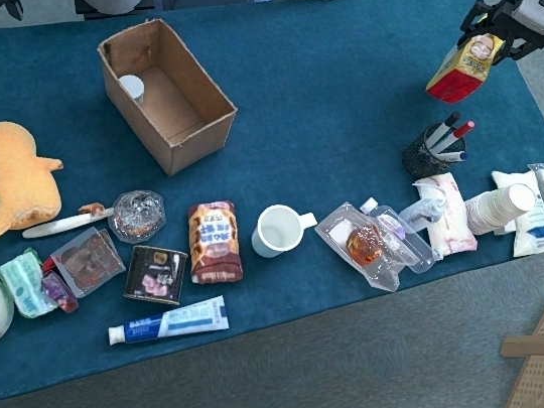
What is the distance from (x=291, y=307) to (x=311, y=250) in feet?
0.381

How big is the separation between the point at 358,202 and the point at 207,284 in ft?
1.143

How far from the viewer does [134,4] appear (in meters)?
0.972

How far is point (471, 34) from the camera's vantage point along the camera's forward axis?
879 mm

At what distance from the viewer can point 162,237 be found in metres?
0.849

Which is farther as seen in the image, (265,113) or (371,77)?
(371,77)

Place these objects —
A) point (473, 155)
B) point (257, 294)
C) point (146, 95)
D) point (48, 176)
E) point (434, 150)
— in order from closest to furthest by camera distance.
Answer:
point (48, 176) < point (257, 294) < point (146, 95) < point (434, 150) < point (473, 155)

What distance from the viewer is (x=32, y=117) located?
85.9 centimetres

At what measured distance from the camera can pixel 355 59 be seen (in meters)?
1.070

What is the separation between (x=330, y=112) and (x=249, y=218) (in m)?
0.307

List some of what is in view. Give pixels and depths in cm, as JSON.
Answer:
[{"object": "yellow red snack box", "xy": [455, 87], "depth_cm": 92.4}, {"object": "clear bag", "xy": [366, 235], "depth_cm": 87.0}, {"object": "cardboard box", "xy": [149, 52], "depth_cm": 88.2}, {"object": "yellow plush toy", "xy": [13, 170], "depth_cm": 72.4}, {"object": "brown biscuit snack packet", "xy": [214, 251], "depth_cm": 81.9}]

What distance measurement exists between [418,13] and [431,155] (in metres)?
0.453

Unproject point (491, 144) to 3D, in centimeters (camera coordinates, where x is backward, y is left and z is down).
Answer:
(-107.9, -49.0, -13.5)

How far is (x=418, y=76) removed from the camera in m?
1.095

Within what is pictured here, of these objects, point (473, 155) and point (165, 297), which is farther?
point (473, 155)

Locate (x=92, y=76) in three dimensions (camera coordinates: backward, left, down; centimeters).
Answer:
(-91.3, 37.1, -26.4)

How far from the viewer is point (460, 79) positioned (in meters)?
0.897

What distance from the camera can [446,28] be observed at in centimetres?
116.0
